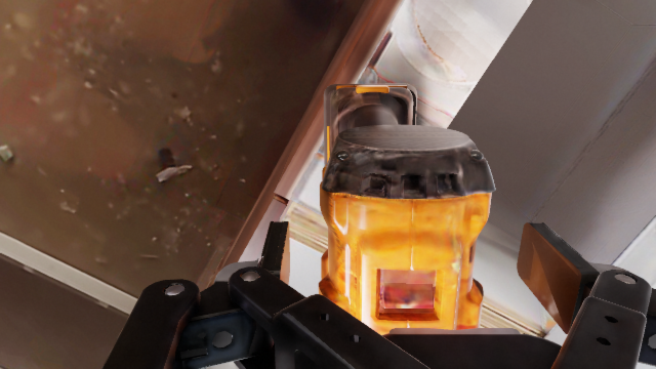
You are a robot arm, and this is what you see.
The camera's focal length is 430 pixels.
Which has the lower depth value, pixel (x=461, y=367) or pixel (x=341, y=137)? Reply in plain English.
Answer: Pixel (x=461, y=367), I think.
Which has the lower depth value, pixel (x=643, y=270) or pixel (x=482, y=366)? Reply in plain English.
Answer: Pixel (x=482, y=366), I think.
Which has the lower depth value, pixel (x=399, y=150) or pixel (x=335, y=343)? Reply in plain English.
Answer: Pixel (x=335, y=343), I think.
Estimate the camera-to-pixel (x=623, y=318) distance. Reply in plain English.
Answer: 0.090 meters or so.
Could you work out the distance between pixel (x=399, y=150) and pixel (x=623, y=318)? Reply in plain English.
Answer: Roughly 0.071 meters.
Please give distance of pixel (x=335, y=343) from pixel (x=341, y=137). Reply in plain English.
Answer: Around 0.085 meters, point to point.
